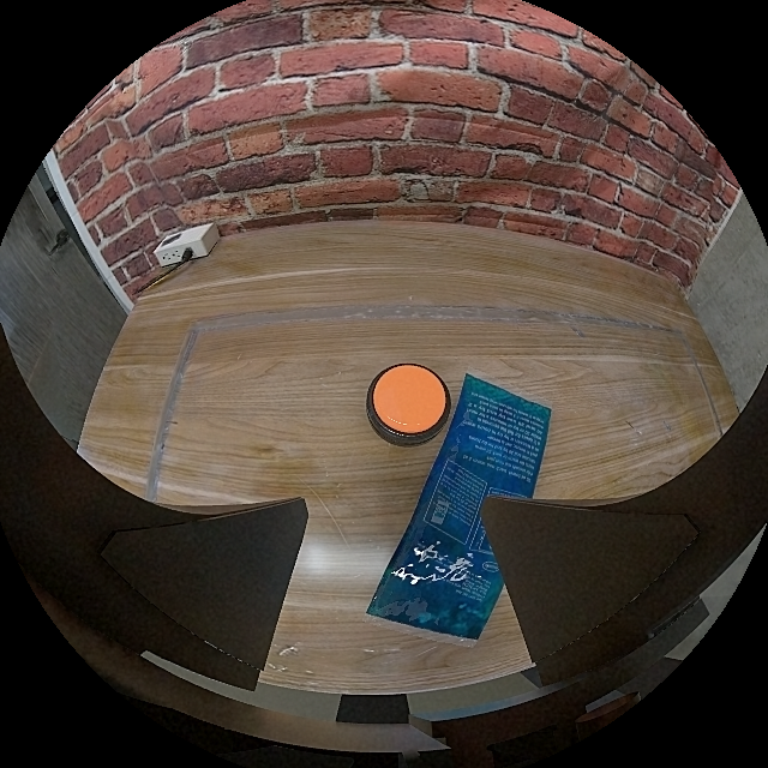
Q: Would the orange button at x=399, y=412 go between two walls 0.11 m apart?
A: yes
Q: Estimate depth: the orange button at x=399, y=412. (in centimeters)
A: 26.8 cm
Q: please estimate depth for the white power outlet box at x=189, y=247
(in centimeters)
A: 42.7 cm
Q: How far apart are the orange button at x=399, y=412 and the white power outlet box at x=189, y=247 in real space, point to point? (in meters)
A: 0.535 m
